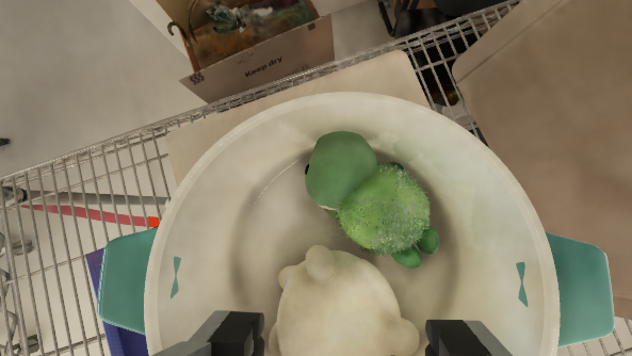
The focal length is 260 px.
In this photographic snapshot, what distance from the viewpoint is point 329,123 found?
10.8 centimetres

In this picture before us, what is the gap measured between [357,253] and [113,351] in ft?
0.782

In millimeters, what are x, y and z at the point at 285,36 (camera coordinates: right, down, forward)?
(-85, -396, 730)

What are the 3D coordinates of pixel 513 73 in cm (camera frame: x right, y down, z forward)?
(23.2, -12.3, 29.7)

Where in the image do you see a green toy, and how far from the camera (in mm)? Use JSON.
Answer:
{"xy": [393, 199], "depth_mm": 109}

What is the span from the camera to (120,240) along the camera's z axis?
9.1cm

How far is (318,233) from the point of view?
13.9 centimetres

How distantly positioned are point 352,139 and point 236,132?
0.051 meters

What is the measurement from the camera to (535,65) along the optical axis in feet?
0.906

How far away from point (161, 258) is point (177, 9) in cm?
101.8

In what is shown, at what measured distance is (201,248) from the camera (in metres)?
0.111

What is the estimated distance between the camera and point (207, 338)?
6.8 cm

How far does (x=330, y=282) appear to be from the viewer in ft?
0.365

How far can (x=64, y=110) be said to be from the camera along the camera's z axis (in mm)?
1224

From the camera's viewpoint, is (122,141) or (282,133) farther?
(122,141)

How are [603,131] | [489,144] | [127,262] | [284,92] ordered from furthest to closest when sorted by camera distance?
[489,144] → [603,131] → [284,92] → [127,262]

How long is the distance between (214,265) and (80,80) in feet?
5.226

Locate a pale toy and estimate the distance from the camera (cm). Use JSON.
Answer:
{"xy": [323, 296], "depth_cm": 11.0}

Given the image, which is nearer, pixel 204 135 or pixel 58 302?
pixel 204 135
